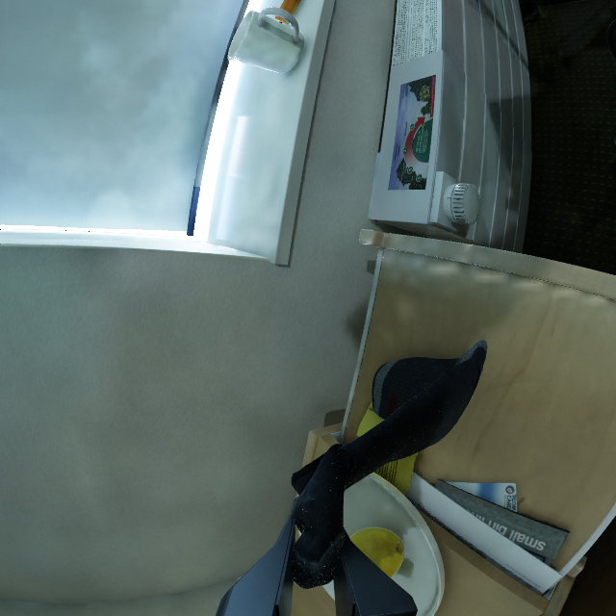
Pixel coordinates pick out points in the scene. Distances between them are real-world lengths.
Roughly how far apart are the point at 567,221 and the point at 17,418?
124.9cm

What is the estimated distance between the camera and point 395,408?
29.6 centimetres

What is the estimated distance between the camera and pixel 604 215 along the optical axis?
53.8 cm

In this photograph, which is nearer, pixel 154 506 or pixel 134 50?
pixel 154 506

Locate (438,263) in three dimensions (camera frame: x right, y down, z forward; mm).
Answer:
(133, -45, 295)

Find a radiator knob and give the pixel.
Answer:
[465,213]

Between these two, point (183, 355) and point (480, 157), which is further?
point (480, 157)

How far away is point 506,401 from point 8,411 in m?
0.584

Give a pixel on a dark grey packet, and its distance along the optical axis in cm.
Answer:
[545, 548], 16.0 cm

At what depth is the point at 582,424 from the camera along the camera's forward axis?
0.166 meters

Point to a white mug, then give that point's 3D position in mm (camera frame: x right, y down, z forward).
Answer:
(280, 55), at (-41, -376, 355)

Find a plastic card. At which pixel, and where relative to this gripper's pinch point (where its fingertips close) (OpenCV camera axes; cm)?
(495,492), offset (17.4, 5.7, 7.8)

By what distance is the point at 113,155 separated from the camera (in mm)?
542

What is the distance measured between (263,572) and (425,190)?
1.480ft

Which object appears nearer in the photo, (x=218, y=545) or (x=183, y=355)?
(x=183, y=355)

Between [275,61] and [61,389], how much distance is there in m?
0.554

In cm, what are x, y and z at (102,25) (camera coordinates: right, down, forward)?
(-49.0, -67.4, 39.9)

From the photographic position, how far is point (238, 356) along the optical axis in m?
0.439

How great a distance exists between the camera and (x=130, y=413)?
36.7cm

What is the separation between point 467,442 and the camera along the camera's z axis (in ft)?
0.843

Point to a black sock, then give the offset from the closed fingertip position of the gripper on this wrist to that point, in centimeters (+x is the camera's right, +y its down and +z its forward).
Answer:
(406, 407), offset (5.0, -6.3, 1.5)

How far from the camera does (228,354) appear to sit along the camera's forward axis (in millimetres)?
430
